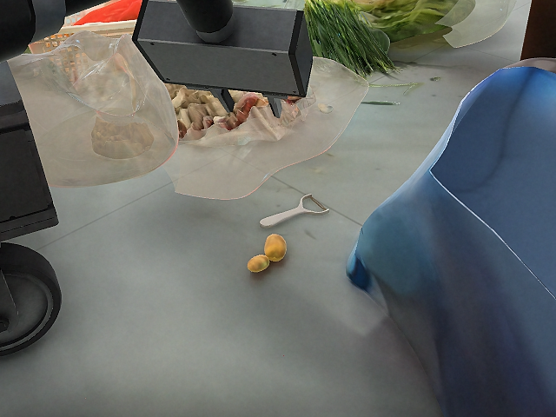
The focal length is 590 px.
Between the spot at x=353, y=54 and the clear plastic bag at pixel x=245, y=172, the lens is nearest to the clear plastic bag at pixel x=245, y=172.
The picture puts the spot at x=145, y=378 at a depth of 28.4 inches.
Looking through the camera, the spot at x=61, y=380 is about 28.4 inches away.
